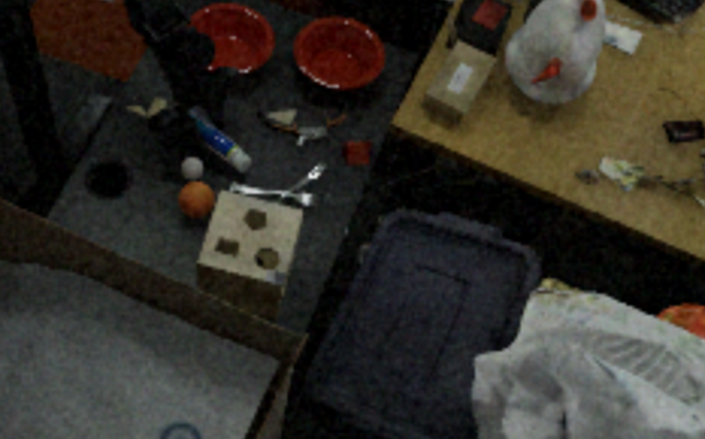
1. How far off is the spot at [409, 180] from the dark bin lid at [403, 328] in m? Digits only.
1.25
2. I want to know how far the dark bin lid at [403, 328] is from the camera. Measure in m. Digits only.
1.34
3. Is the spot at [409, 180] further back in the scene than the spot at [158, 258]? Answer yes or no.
Yes.
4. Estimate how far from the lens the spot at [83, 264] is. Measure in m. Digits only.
1.13
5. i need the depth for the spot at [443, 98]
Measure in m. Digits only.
1.68
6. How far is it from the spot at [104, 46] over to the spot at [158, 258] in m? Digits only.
1.36
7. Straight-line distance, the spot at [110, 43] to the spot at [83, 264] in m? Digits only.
1.67
